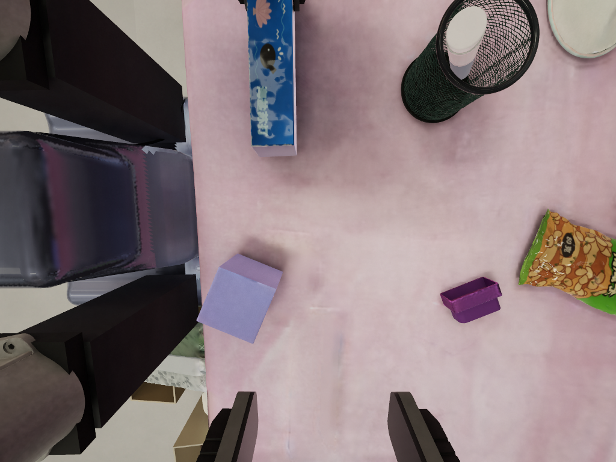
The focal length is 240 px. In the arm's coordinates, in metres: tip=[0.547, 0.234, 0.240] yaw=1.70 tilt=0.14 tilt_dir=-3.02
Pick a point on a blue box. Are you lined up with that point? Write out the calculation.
Blue box: at (265, 138)
Going straight down, the gripper lands at: (312, 263)
Gap right in the picture ≈ -0.049 m
Gap up in the picture ≈ 0.151 m
Picture right, in the arm's axes = (cos(yaw), sin(yaw)) = (cos(1.70), sin(1.70)) = (-0.129, 0.992)
Picture up, in the arm's axes = (-sin(yaw), cos(yaw)) = (-0.992, -0.129)
Move = gap right · picture right + gap up · picture up = -0.049 · (-0.129, 0.992) + 0.151 · (-0.992, -0.129) = (-0.143, -0.068) m
New position = tip + move = (0.547, 0.234) + (-0.143, -0.068) = (0.404, 0.166) m
Distance to move = √((-0.143)² + (-0.068)²) = 0.158 m
Lined up (within 0.02 m)? 0.158 ≥ 0.02, so no
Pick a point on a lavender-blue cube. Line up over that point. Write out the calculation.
Lavender-blue cube: at (243, 315)
Going straight down, the gripper lands at: (312, 263)
Gap right in the picture ≈ -0.078 m
Gap up in the picture ≈ -0.041 m
Picture right, in the arm's axes = (cos(yaw), sin(yaw)) = (cos(1.70), sin(1.70)) = (-0.129, 0.992)
Picture up, in the arm's axes = (-sin(yaw), cos(yaw)) = (-0.992, -0.129)
Move = gap right · picture right + gap up · picture up = -0.078 · (-0.129, 0.992) + (-0.041) · (-0.992, -0.129) = (0.051, -0.072) m
New position = tip + move = (0.547, 0.234) + (0.051, -0.072) = (0.598, 0.162) m
Distance to move = √(0.051² + (-0.072)²) = 0.088 m
Lined up before the move (within 0.02 m)? 0.088 ≥ 0.02, so no
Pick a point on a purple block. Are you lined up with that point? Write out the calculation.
Purple block: at (478, 293)
Going straight down, the gripper lands at: (312, 263)
Gap right in the picture ≈ 0.214 m
Gap up in the picture ≈ -0.033 m
Picture right, in the arm's axes = (cos(yaw), sin(yaw)) = (cos(1.70), sin(1.70)) = (-0.129, 0.992)
Picture up, in the arm's axes = (-sin(yaw), cos(yaw)) = (-0.992, -0.129)
Move = gap right · picture right + gap up · picture up = 0.214 · (-0.129, 0.992) + (-0.033) · (-0.992, -0.129) = (0.005, 0.217) m
New position = tip + move = (0.547, 0.234) + (0.005, 0.217) = (0.552, 0.451) m
Distance to move = √(0.005² + 0.217²) = 0.217 m
Lined up (within 0.02 m)? 0.217 ≥ 0.02, so no
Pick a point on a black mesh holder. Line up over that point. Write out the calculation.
Black mesh holder: at (425, 70)
Going straight down, the gripper lands at: (312, 263)
Gap right in the picture ≈ 0.116 m
Gap up in the picture ≈ 0.220 m
Picture right, in the arm's axes = (cos(yaw), sin(yaw)) = (cos(1.70), sin(1.70)) = (-0.129, 0.992)
Picture up, in the arm's axes = (-sin(yaw), cos(yaw)) = (-0.992, -0.129)
Move = gap right · picture right + gap up · picture up = 0.116 · (-0.129, 0.992) + 0.220 · (-0.992, -0.129) = (-0.233, 0.087) m
New position = tip + move = (0.547, 0.234) + (-0.233, 0.087) = (0.314, 0.321) m
Distance to move = √((-0.233)² + 0.087²) = 0.249 m
Lined up before the move (within 0.02 m)? 0.249 ≥ 0.02, so no
